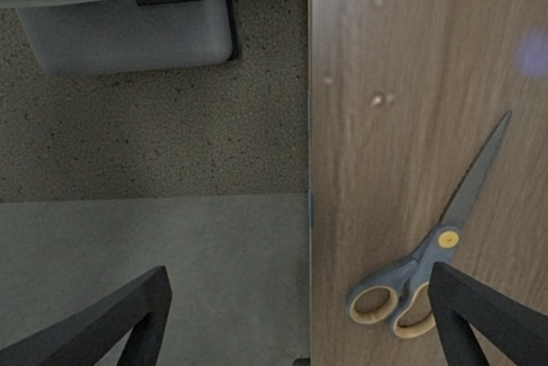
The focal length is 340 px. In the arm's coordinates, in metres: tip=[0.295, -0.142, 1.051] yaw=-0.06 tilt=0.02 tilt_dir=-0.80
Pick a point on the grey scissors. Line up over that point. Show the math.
Grey scissors: pixel (425, 258)
Where the gripper would land: (287, 33)
Gap right in the image: about 0.095 m
Gap up in the image: about -0.084 m
Image right, in the arm's axes = (cos(yaw), sin(yaw)) = (cos(-0.06), sin(-0.06)) = (0.998, -0.060)
Image up, in the arm's axes = (-sin(yaw), cos(yaw)) = (0.060, 0.998)
Move = gap right * image right + gap up * image up = 0.095 * (0.998, -0.060) + (-0.084) * (0.060, 0.998) = (0.090, -0.090) m
Goal = tip + move = (0.295, -0.142) + (0.090, -0.090) = (0.385, -0.232) m
Distance to move = sqrt(0.090^2 + (-0.090)^2) = 0.127 m
Lined up to begin with (within 0.02 m)? 0.127 >= 0.02, so no
